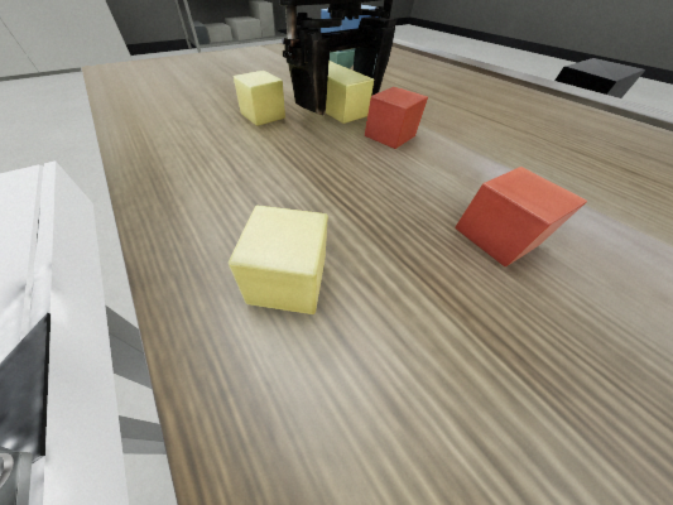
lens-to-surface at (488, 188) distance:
11 cm
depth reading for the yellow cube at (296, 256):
8 cm
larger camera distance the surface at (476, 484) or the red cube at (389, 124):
the red cube at (389, 124)
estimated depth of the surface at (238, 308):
9 cm
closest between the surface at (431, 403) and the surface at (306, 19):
the surface at (431, 403)
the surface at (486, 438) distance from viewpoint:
8 cm
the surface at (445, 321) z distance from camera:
10 cm
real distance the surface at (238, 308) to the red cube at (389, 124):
16 cm
